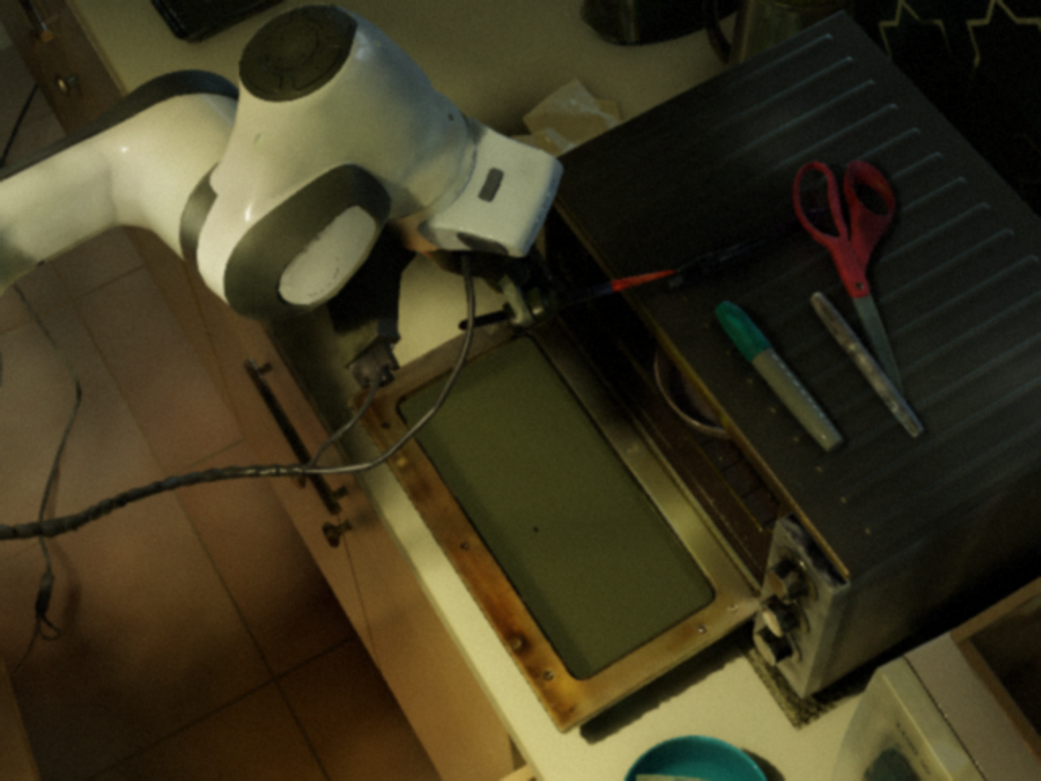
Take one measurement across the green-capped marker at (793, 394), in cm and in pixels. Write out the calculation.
Real span ≈ 8.9 cm
Edge pixels: (760, 353), (836, 448)
Span in the image = sqrt((836 - 760)^2 + (448 - 353)^2) = 122 px
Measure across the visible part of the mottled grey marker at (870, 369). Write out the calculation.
Real span ≈ 13.3 cm
Edge pixels: (814, 294), (919, 435)
Span in the image = sqrt((919 - 814)^2 + (435 - 294)^2) = 176 px
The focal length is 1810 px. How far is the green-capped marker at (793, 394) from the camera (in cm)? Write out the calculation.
Distance = focal length * real span / span in the image = 1810 * 8.9 / 122 = 132.0 cm
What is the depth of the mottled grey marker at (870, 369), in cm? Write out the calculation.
Distance = focal length * real span / span in the image = 1810 * 13.3 / 176 = 136.8 cm
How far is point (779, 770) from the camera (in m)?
1.434
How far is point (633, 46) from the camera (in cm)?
180.3
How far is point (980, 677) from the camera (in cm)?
108.7
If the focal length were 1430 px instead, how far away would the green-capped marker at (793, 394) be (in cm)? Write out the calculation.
Distance = focal length * real span / span in the image = 1430 * 8.9 / 122 = 104.3 cm
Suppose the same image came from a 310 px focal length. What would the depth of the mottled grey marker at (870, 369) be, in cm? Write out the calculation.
Distance = focal length * real span / span in the image = 310 * 13.3 / 176 = 23.4 cm
